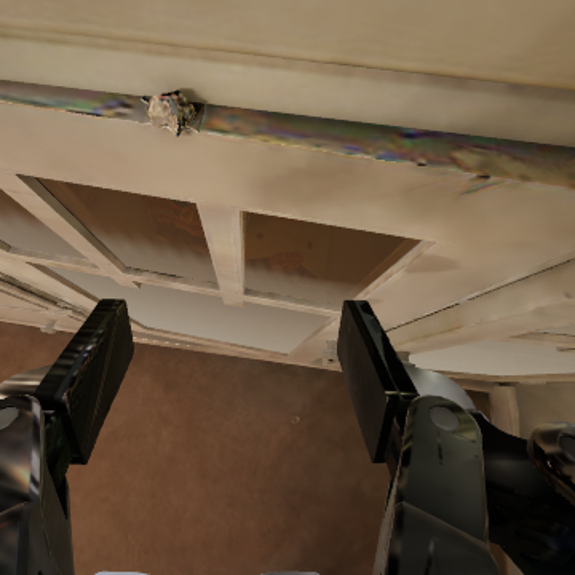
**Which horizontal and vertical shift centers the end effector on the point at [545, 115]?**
You'd go 10.8 centimetres to the right and 5.8 centimetres up.

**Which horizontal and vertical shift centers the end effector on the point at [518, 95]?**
You'd go 9.4 centimetres to the right and 6.5 centimetres up.

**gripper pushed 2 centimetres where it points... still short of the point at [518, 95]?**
yes

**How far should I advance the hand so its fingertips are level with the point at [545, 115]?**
The point at [545, 115] is 3.4 centimetres ahead.

